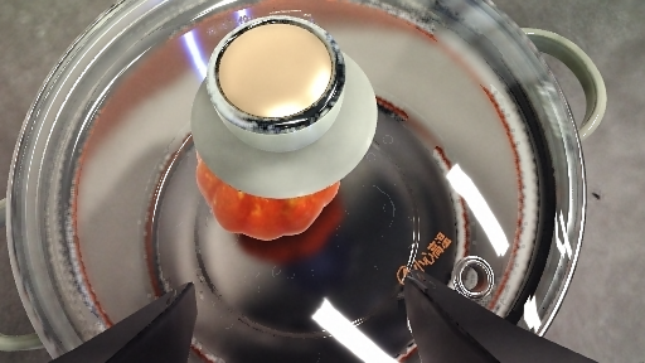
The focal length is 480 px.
Taking depth into account, the green pot at (565, 48) and the spot at (287, 130) are 167 mm apart.
The spot at (591, 173) and the spot at (28, 345) are 350 mm apart.
The depth of the spot at (591, 173) is 341 mm.
From the viewpoint of this photo, the green pot at (565, 48) is 239 mm away.
The Euclidean distance from the spot at (446, 332) to the spot at (583, 340) measures 254 mm.
The spot at (29, 9) and the spot at (480, 344) are 475 mm apart.
